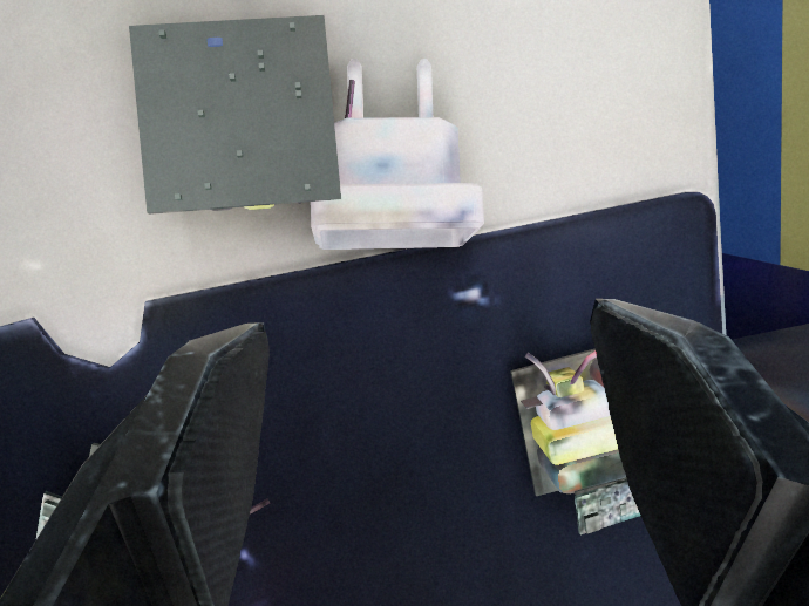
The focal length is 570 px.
the circuit board seen at x=242, y=104 est. width ... 4.5 cm
